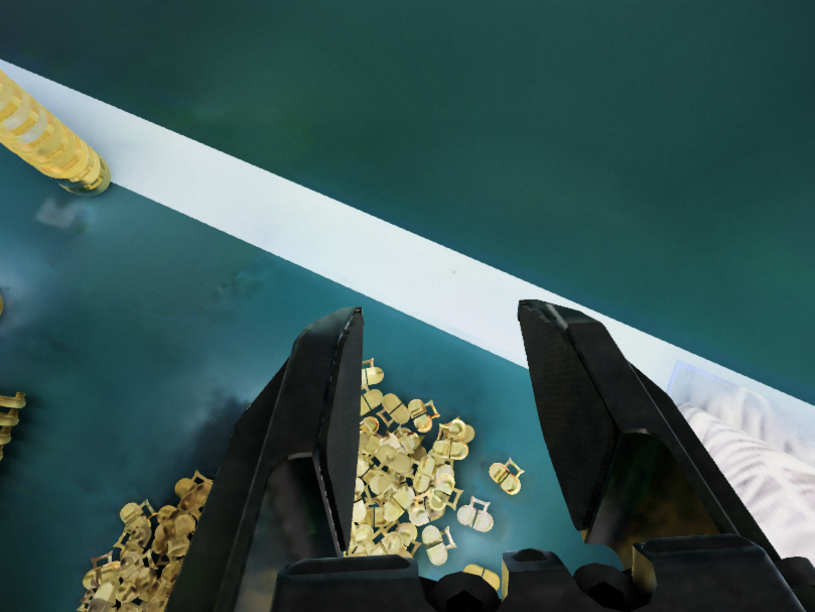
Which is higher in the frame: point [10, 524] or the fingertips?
the fingertips

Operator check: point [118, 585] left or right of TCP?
left

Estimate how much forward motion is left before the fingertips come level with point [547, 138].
24.9 centimeters

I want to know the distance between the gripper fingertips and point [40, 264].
32.4 centimeters

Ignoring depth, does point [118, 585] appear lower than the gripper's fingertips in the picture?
yes

